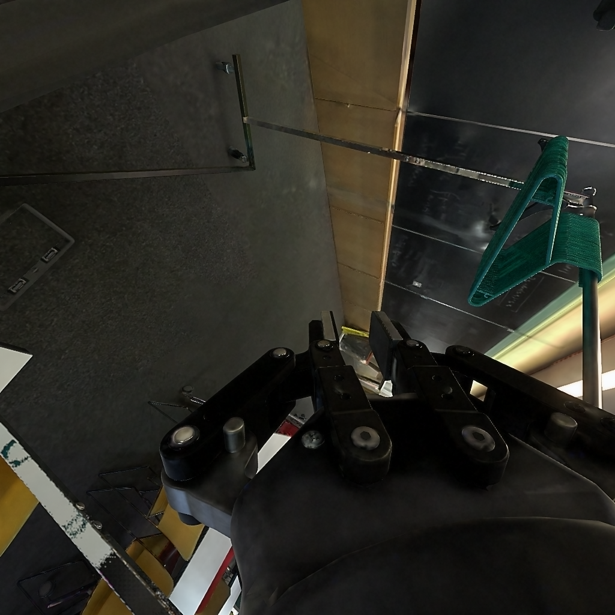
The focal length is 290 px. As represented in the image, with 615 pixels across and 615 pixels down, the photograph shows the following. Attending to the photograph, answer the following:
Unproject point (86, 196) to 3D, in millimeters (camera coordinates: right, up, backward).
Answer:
(-848, 428, -1119)

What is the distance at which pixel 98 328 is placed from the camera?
4.517 feet

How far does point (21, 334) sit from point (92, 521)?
1100mm

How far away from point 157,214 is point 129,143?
0.313 metres

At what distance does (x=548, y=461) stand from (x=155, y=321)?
1.833 metres

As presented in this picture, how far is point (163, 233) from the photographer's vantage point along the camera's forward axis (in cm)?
147.1

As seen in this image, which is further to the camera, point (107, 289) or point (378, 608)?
point (107, 289)

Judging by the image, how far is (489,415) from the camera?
0.105m

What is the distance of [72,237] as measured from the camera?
113.5cm

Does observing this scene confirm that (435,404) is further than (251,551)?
Yes

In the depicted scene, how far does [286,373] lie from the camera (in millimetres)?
109

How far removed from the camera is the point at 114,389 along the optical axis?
5.241 feet

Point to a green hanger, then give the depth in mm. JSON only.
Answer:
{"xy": [559, 189], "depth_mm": 625}

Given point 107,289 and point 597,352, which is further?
point 107,289

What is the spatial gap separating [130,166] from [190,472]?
1.480 metres

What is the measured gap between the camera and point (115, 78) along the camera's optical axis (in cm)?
104.9

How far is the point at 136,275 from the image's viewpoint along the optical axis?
1434mm

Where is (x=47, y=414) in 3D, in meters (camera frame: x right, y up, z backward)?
(-1.187, -0.486, -1.328)
